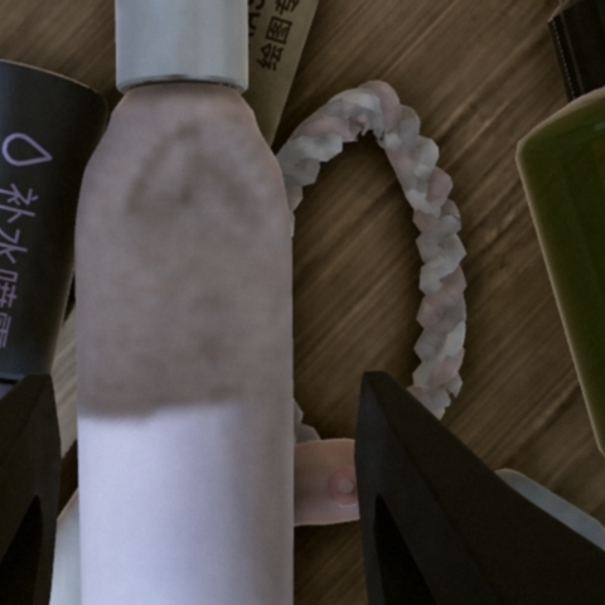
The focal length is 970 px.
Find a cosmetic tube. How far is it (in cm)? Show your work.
Location: (194, 474)
Endpoints: (75, 343), (292, 341)
Span in the image = sqrt((292 - 75)**2 + (343 - 341)**2) = 217 px
Physical span ~ 3.3 cm
Distance from the camera = focal length * physical span / span in the image = 970 * 3.3 / 217 = 14.8 cm
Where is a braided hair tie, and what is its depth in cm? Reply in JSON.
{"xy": [409, 164], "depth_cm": 16.5}
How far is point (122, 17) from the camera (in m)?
0.141
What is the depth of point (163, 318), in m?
0.144
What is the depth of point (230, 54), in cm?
13.9
